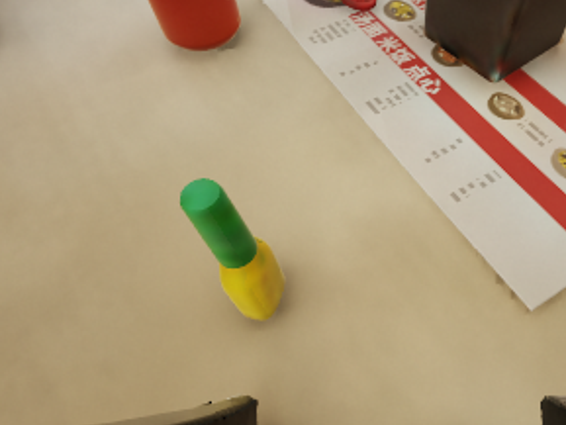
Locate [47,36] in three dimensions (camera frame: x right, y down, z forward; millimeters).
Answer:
(-188, -149, 411)

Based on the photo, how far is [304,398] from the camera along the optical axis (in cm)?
21.3

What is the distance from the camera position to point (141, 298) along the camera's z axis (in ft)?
0.853

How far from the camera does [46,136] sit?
344mm

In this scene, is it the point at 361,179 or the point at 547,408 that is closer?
the point at 547,408

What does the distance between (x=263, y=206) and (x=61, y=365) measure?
13.2 cm

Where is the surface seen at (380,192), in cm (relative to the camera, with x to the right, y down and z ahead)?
(6.6, -1.3, 26.7)

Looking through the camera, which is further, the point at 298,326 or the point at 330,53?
the point at 330,53

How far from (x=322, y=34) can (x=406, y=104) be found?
0.106 metres

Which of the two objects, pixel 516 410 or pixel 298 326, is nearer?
pixel 516 410

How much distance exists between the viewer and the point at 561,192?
240mm

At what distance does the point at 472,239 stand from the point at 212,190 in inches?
6.12

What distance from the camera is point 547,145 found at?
0.261 m

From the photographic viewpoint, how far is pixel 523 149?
0.262 m

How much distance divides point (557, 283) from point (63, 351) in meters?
0.266

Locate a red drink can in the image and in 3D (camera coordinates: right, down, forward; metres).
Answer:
(198, 16), at (-0.056, -0.146, 0.339)

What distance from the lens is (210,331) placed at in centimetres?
24.1

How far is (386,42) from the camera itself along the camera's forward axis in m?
0.342
